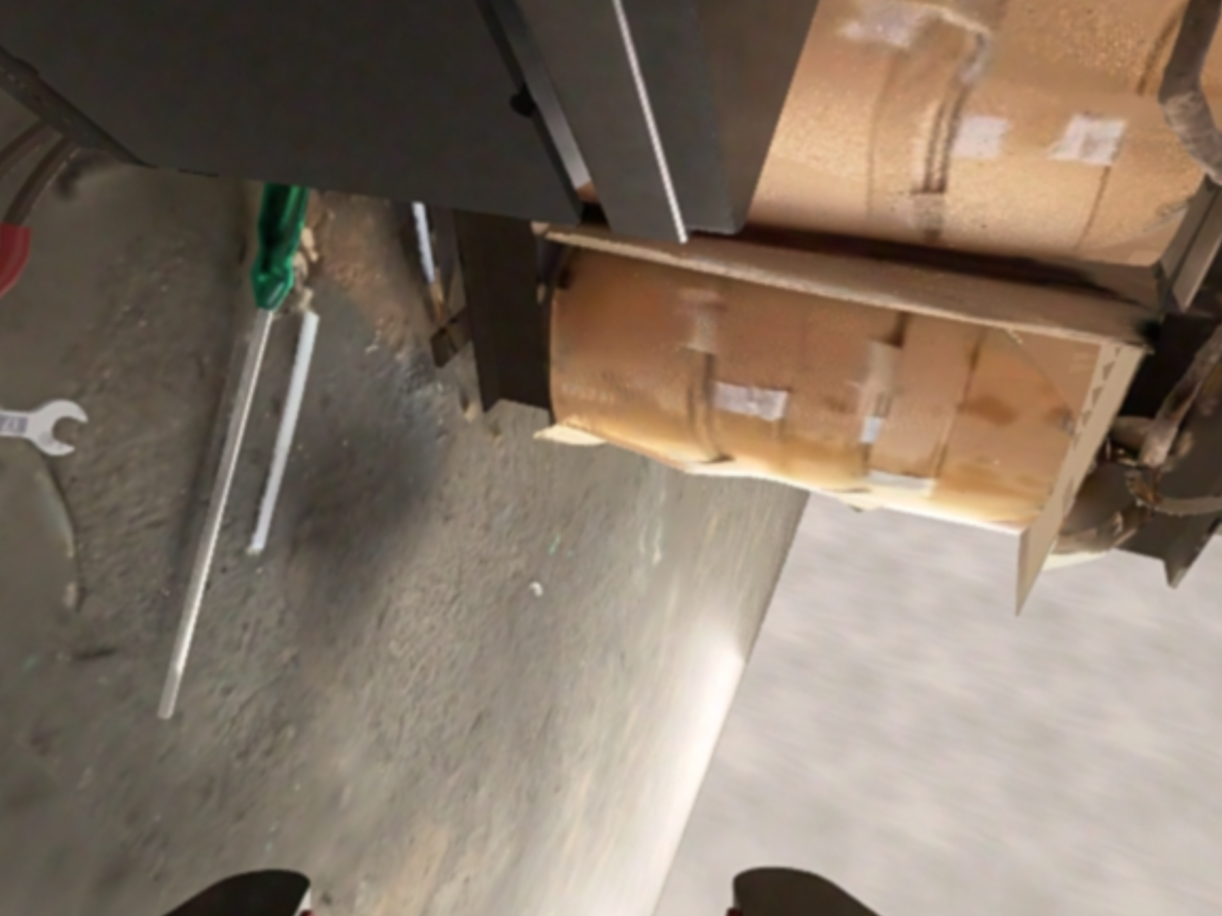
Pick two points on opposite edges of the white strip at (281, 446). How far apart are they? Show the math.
Real size: about 20.0 cm
Edges: (258, 548), (312, 314)
Size in pixels = sqrt((312 - 258)^2 + (548 - 314)^2) = 240 px
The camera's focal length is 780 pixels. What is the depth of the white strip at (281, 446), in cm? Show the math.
Depth = focal length * real size / size in pixels = 780 * 20.0 / 240 = 65.0 cm
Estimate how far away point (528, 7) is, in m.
0.11
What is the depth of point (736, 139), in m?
0.13
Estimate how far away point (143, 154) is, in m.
0.20
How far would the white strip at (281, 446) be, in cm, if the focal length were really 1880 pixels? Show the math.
Depth = focal length * real size / size in pixels = 1880 * 20.0 / 240 = 156.7 cm
